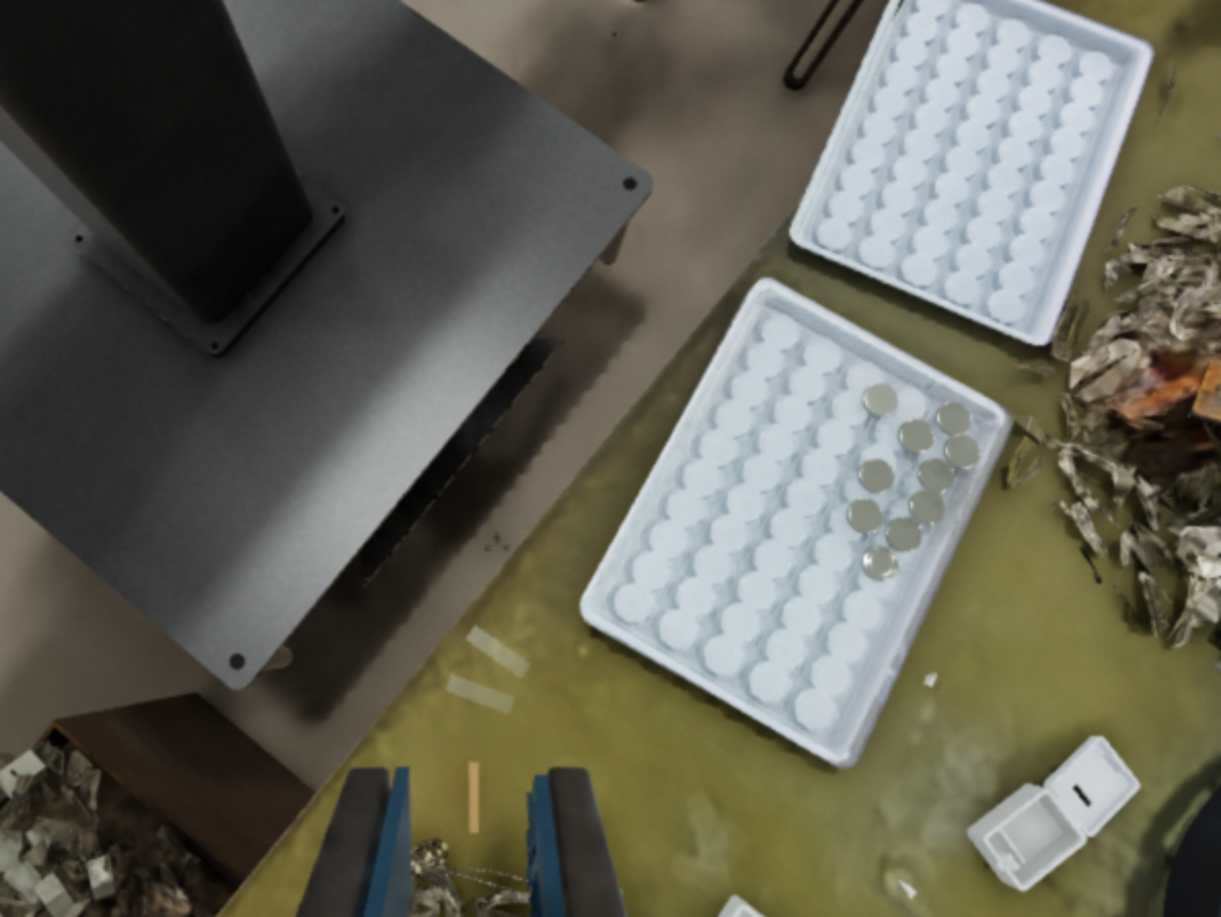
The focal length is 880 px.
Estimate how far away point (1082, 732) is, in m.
0.282
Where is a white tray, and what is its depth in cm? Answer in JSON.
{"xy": [1020, 122], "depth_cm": 32.1}
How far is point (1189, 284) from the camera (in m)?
0.297
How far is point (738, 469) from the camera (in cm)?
28.8
